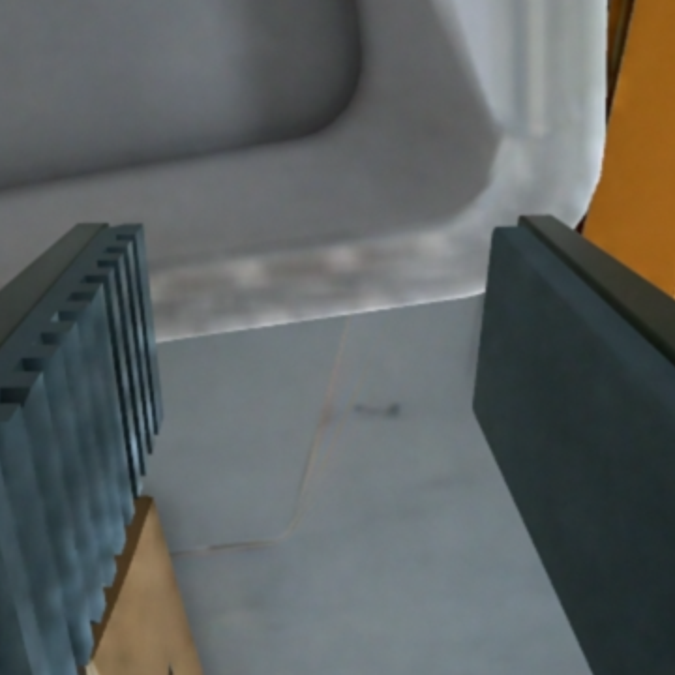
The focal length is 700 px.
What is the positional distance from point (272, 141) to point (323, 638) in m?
0.176

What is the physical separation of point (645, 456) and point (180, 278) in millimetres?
78

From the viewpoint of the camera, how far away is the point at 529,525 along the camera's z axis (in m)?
0.065

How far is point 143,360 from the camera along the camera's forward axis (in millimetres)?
73

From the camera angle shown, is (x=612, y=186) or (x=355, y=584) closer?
(x=612, y=186)

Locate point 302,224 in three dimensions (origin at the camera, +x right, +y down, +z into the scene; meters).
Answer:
(-0.006, -0.019, 0.116)

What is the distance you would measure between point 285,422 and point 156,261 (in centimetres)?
12.0

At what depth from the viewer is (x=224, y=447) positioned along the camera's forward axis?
0.735 ft

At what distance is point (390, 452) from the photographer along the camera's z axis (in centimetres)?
22.9

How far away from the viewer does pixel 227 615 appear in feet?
0.817

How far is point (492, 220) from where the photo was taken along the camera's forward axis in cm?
10.8

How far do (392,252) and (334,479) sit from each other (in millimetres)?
137

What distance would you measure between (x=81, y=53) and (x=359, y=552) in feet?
0.579

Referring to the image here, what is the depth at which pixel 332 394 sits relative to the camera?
0.722ft

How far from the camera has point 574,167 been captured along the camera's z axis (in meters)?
0.106

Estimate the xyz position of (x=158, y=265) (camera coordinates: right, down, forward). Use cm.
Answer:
(-2.8, -1.1, 10.9)

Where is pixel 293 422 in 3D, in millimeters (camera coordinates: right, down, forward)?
(-14, 27, 223)

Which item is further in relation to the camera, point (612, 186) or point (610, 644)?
point (612, 186)

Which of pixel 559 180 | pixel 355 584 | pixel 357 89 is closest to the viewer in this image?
pixel 559 180

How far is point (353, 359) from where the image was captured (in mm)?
216

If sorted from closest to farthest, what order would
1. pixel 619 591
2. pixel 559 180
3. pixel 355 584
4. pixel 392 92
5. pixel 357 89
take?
pixel 619 591, pixel 559 180, pixel 392 92, pixel 357 89, pixel 355 584

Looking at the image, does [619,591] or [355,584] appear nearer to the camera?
[619,591]

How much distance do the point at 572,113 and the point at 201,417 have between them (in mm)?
150
